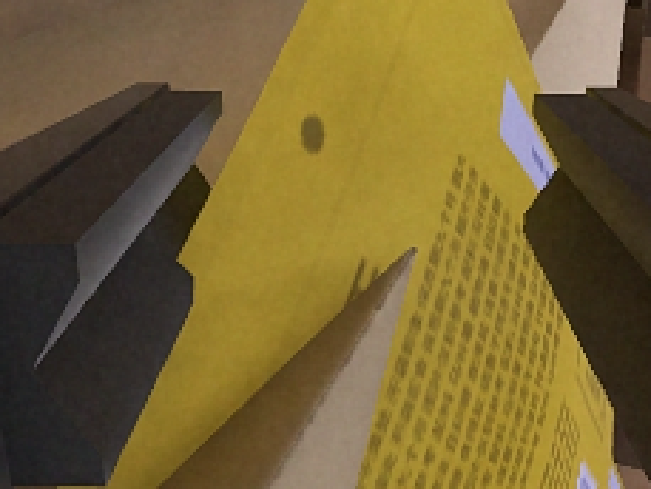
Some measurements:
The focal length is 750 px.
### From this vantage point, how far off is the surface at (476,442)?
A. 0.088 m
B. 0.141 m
B

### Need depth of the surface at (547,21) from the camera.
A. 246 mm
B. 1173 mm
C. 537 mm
A

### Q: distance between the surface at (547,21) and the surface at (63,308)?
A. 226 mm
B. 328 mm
A

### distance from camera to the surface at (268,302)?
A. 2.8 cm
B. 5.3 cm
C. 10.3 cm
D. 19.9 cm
C

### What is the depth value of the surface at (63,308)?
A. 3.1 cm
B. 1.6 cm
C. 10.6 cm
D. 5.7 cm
D

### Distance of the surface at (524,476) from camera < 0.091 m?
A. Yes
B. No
B

